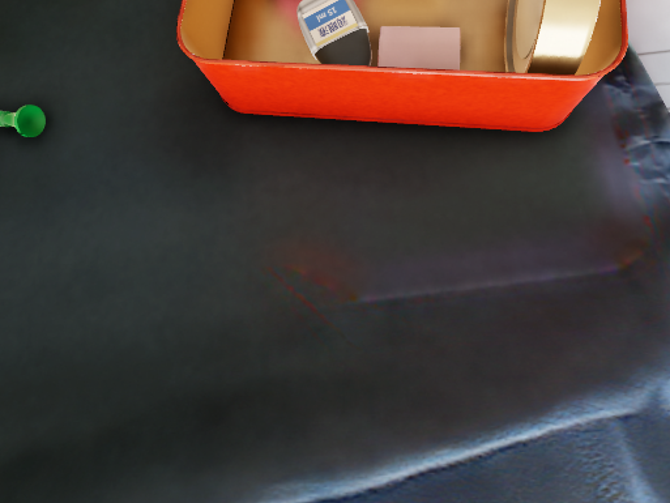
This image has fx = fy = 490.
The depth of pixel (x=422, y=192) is twenty-three centimetres.
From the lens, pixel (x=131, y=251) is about twenty-four centimetres away.
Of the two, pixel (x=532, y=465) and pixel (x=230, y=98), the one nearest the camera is pixel (x=532, y=465).
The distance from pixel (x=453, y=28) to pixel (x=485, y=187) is eight centimetres.
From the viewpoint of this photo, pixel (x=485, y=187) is twenty-three centimetres away.
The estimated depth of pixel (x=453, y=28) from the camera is twenty-two centimetres.
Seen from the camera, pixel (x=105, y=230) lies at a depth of twenty-four centimetres.
